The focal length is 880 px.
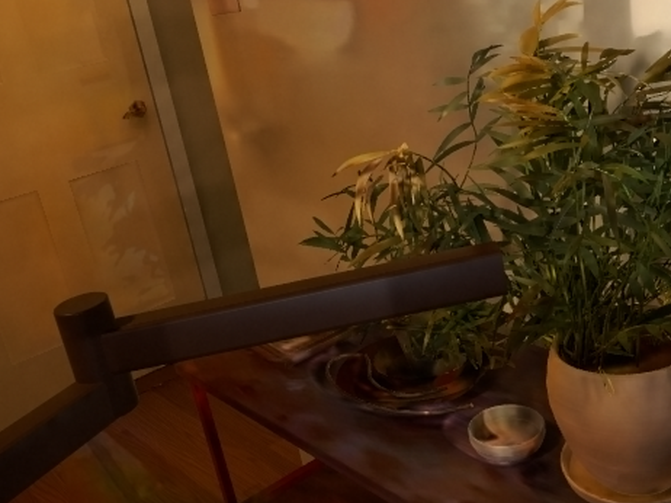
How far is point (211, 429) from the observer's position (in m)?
1.457

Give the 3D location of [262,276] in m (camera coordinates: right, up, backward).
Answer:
(-0.154, -0.054, -1.894)

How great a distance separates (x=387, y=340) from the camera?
1.311 meters

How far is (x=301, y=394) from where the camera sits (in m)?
1.249

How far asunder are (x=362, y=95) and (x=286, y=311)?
3.090ft

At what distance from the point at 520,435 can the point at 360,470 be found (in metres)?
0.194

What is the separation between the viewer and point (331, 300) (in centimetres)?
49.3

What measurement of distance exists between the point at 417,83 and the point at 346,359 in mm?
421

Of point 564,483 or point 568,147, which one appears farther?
point 564,483

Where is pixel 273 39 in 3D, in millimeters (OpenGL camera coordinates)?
(-105, 366, -1539)

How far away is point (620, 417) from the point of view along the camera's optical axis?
32.04 inches

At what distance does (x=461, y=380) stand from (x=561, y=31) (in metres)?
0.475

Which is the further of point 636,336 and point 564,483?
point 564,483

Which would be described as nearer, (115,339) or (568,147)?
(115,339)

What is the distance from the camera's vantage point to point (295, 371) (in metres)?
1.320

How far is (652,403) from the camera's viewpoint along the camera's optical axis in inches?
31.64

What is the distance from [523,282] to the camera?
911 millimetres
